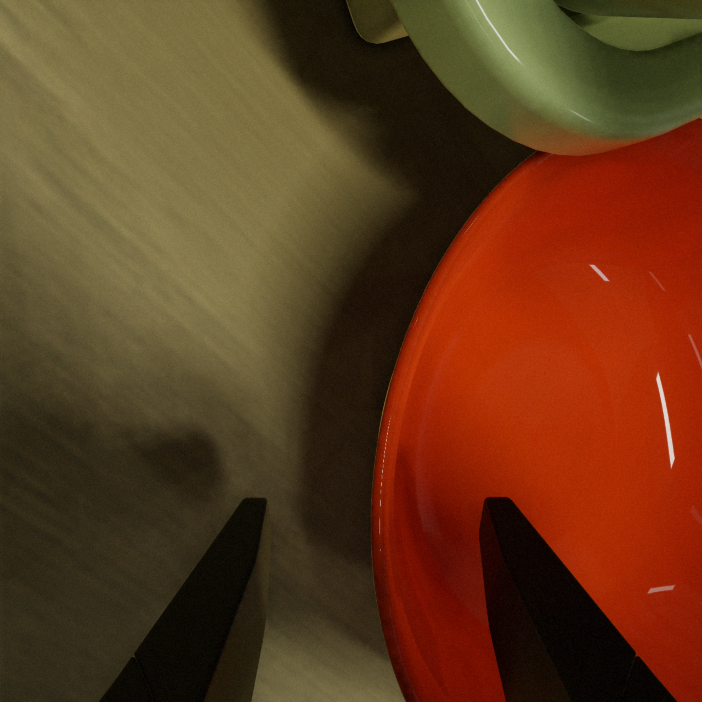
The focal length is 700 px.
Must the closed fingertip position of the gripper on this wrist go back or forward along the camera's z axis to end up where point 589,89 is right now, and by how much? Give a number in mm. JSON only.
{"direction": "back", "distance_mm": 17}

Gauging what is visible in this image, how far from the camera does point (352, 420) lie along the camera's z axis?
16.2 centimetres

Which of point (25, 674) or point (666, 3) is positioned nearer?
point (666, 3)

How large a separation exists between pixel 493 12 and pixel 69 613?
12.7 centimetres

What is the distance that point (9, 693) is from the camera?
129mm

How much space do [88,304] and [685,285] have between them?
0.150 meters

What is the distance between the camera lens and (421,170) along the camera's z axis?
167 millimetres

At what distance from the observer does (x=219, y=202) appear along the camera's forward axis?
0.470 ft

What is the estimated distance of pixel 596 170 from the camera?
0.474 ft

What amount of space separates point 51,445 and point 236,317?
0.044 m

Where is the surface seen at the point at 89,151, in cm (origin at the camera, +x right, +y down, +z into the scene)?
(-4.9, -3.8, 13.1)

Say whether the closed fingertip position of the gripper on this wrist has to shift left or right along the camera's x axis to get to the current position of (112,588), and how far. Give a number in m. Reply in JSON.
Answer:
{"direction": "left", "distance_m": 0.051}

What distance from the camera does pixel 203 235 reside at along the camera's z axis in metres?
0.142

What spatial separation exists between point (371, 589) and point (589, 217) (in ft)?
0.339

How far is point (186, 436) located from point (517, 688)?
0.256 ft

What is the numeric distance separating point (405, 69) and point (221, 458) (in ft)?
0.325

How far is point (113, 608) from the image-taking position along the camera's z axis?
0.451ft

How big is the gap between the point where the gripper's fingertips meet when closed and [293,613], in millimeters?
51

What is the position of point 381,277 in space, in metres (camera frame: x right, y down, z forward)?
(0.007, -0.017, 0.164)

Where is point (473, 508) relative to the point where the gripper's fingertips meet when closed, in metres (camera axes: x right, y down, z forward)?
(0.026, 0.011, 0.054)

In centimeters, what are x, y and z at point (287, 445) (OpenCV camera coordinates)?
(-1.4, 2.1, 15.4)

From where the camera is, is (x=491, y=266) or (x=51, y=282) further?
(x=491, y=266)

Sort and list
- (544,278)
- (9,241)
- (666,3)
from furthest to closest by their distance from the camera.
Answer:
(544,278) → (9,241) → (666,3)

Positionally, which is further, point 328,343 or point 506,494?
point 506,494

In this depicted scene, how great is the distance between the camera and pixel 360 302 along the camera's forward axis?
0.529 ft

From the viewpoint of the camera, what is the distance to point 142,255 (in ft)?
0.447

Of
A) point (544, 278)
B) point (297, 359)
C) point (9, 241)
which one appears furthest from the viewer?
point (544, 278)
